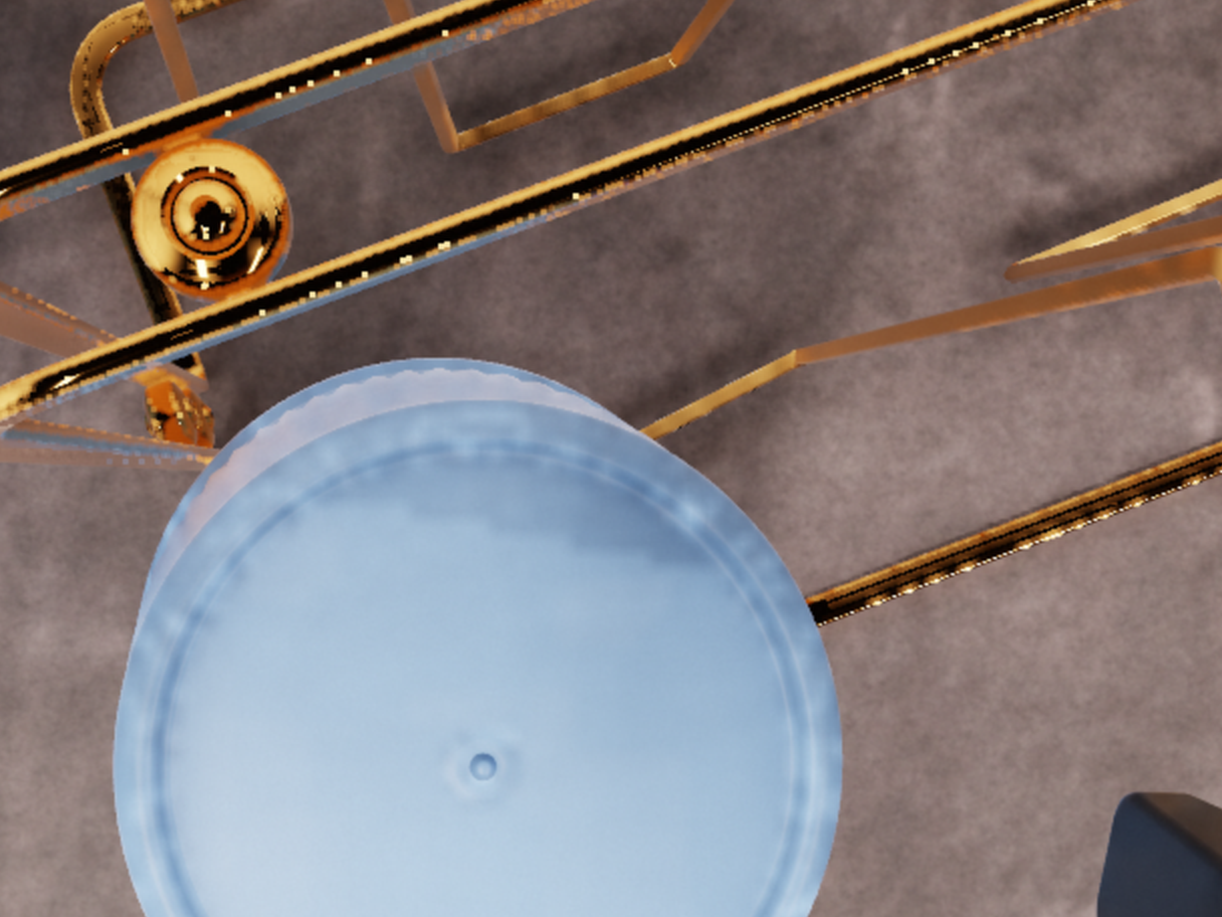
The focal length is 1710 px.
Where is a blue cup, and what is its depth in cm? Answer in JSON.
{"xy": [489, 628], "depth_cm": 13.6}
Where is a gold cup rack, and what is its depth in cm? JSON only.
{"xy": [228, 220], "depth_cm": 10.8}
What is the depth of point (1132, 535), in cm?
29.0
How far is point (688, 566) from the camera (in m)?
0.136
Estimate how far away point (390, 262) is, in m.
0.109
